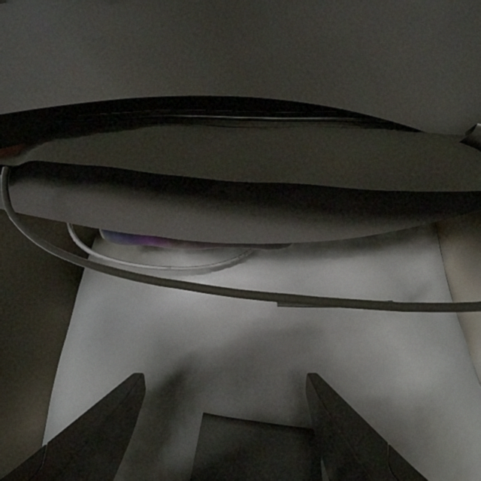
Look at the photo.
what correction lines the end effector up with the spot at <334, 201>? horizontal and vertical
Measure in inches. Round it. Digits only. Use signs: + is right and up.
[2, 3]
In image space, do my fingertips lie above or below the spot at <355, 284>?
Below
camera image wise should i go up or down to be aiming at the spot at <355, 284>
up
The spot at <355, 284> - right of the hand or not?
Yes
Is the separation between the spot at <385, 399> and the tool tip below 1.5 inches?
No
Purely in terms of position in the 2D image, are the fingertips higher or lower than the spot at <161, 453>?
Higher
